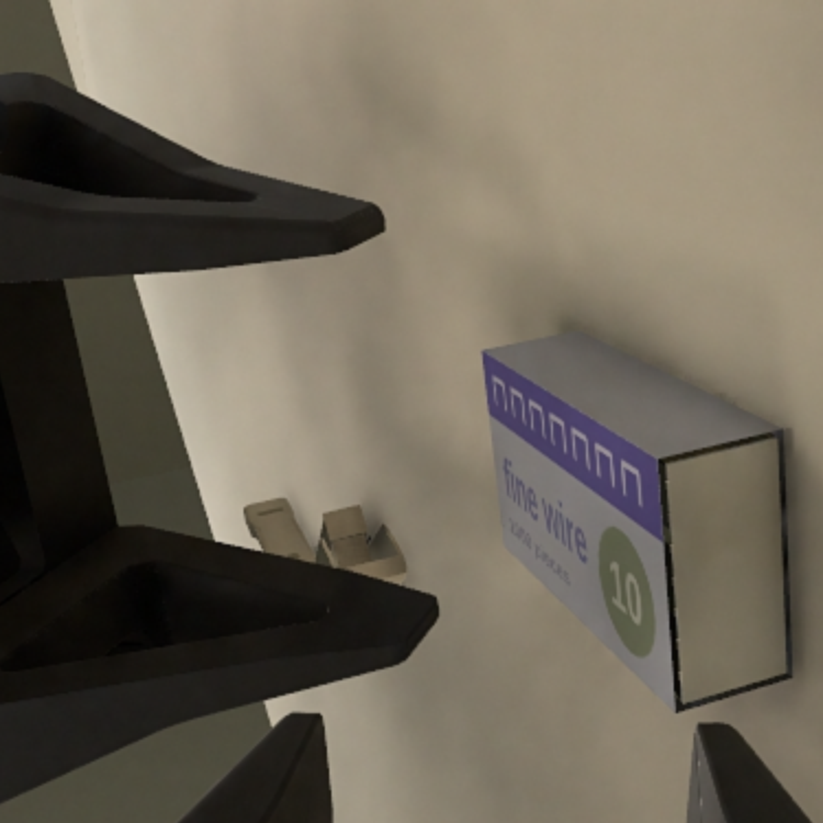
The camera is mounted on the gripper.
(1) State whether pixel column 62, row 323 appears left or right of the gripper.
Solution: Pretty sure it's left.
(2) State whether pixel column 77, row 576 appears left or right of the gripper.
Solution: Pretty sure it's left.
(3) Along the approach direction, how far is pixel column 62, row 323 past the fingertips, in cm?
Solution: Approximately 11.2cm.
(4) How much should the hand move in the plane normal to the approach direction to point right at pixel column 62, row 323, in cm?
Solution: You'd move 7.9cm left and 1.2cm down.
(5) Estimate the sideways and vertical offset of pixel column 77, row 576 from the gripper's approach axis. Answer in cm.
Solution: It's 7.3cm left and 4.5cm down in the gripper's frame.
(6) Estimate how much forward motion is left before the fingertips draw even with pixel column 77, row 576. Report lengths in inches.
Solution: Close to 3.4in.
